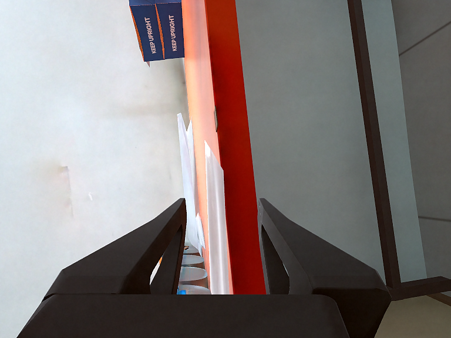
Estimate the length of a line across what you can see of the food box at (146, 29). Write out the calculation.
Real size ≈ 5.7 cm
Edges: (136, 31), (159, 27)
Size in pixels = √((159 - 136)² + (31 - 27)²) = 23 px
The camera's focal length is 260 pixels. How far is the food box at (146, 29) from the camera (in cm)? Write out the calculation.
Depth = focal length × real size / size in pixels = 260 × 5.7 / 23 = 64.4 cm
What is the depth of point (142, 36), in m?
0.664
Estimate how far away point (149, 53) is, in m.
0.721
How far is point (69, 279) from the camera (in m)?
0.065
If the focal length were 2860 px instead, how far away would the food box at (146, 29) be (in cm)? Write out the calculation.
Depth = focal length × real size / size in pixels = 2860 × 5.7 / 23 = 708.8 cm
